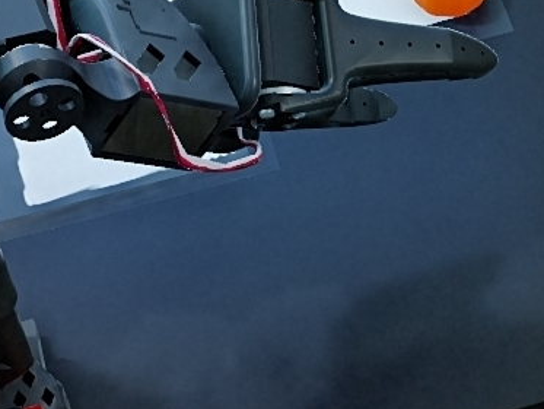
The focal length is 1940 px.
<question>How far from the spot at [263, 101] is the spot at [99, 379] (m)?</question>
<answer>0.164 m</answer>
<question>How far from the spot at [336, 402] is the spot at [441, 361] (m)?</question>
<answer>0.041 m</answer>
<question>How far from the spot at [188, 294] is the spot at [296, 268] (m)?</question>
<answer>0.042 m</answer>
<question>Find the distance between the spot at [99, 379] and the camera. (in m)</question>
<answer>0.719 m</answer>
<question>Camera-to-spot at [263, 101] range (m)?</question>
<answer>0.601 m</answer>
